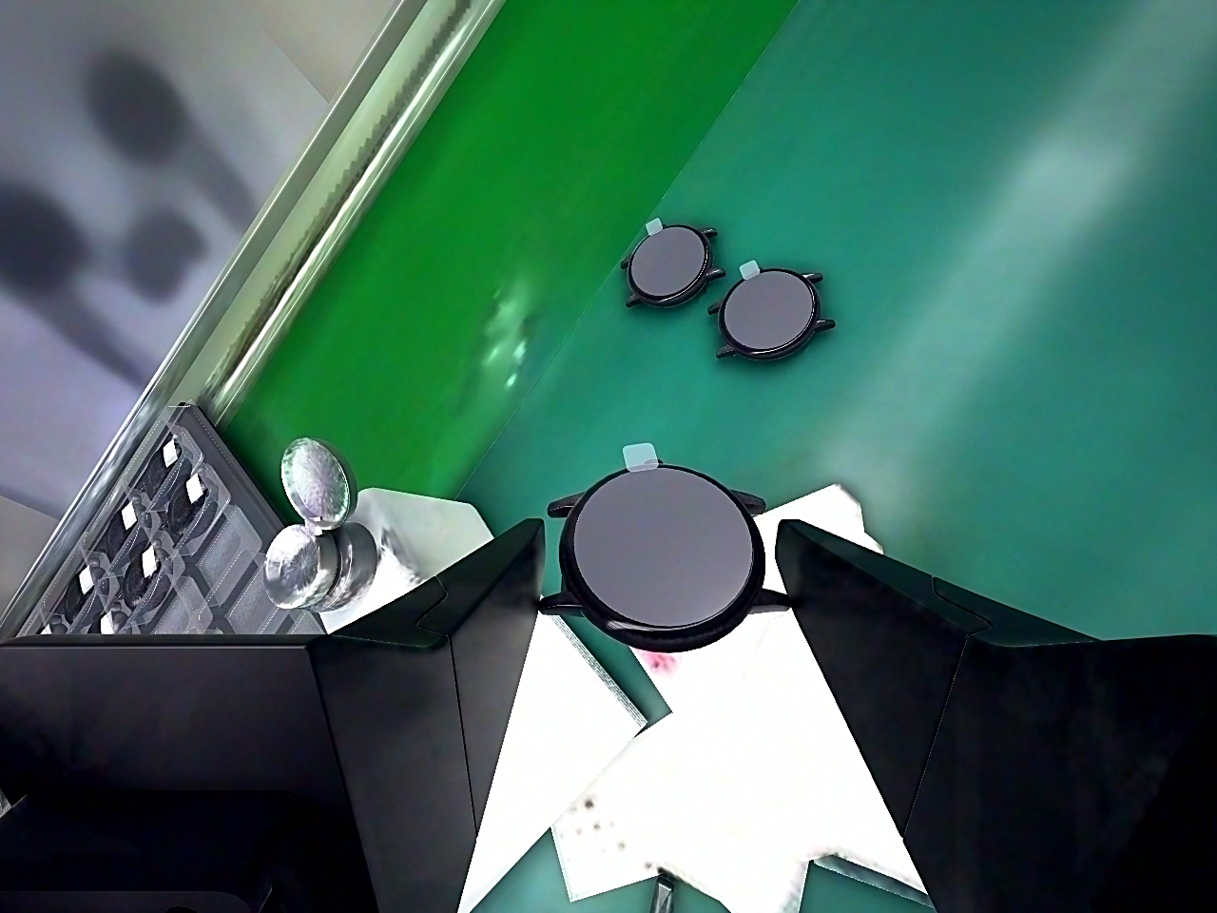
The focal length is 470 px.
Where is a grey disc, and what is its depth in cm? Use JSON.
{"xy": [641, 554], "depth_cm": 10.1}
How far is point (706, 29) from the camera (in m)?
0.292
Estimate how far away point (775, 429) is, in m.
0.219
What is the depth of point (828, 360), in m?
0.216
